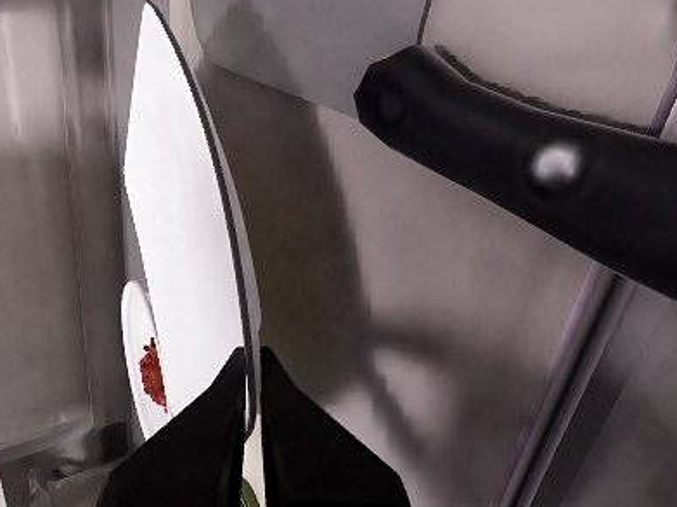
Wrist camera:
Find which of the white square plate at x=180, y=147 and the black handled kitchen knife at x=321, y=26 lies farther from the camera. white square plate
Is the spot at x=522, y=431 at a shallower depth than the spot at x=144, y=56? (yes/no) Yes
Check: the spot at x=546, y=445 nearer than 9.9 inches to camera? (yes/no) Yes
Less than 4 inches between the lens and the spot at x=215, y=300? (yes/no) No
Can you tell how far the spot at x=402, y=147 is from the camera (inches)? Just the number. 4.7
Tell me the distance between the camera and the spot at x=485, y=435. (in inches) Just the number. 5.3
